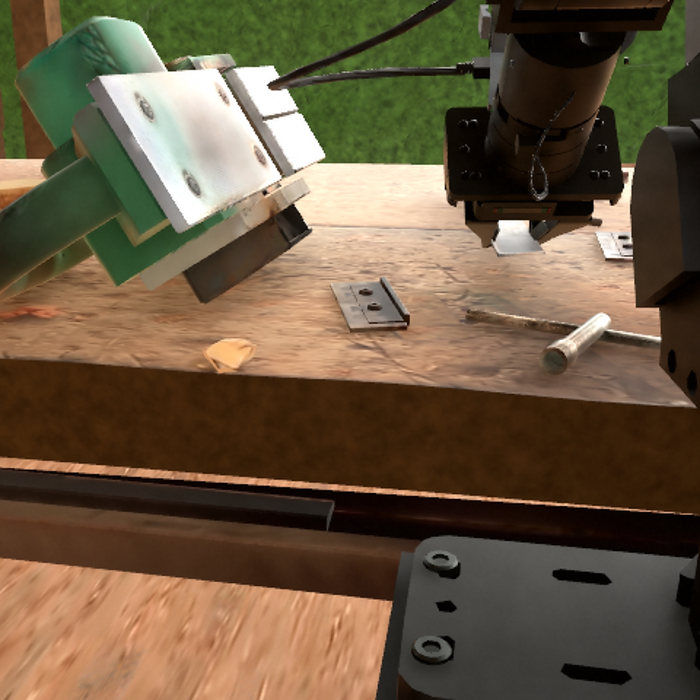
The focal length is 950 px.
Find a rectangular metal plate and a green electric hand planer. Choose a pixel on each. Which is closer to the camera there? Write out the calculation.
Rectangular metal plate: at (365, 304), depth ≈ 56.9 cm
Green electric hand planer: at (127, 193), depth ≈ 45.8 cm
Depths: 45.8 < 56.9
Closer to the camera: green electric hand planer
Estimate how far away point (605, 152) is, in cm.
57.0
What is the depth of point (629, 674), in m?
0.219
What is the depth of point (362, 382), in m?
0.465
